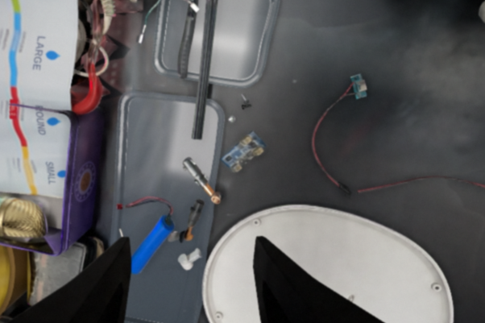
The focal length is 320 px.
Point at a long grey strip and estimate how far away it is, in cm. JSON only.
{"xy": [183, 75], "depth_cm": 27.2}
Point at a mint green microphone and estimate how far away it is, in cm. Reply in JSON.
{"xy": [12, 213], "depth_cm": 28.6}
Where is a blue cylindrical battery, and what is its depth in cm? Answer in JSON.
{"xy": [151, 240], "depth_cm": 30.4}
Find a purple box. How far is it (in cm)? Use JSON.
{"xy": [75, 202], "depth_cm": 28.6}
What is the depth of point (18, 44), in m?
0.24
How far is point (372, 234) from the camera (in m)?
0.28
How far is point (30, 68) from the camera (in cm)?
24.7
